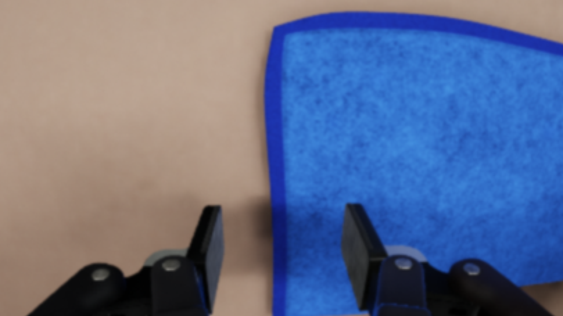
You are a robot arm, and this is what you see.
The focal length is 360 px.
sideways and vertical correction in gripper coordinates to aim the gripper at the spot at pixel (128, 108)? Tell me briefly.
Move the gripper 63mm left and 44mm up.
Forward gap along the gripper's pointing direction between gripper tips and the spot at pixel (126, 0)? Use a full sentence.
In the pointing direction, the distance still to close between the jaws and the spot at pixel (126, 0) is 16mm.
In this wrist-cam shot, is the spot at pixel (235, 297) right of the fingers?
No
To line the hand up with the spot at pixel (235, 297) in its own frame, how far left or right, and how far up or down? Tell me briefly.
Move the gripper 23mm left and 53mm down.
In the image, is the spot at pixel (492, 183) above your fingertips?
Yes.
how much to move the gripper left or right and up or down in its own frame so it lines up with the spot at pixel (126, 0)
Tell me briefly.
It's 61mm left and 88mm up in the gripper's frame.
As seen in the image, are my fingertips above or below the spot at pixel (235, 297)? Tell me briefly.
In the image, the fingertips are above the spot at pixel (235, 297).
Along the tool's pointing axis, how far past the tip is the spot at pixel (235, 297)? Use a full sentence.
Along where the gripper points, the separation between its tips and the spot at pixel (235, 297) is 20mm.
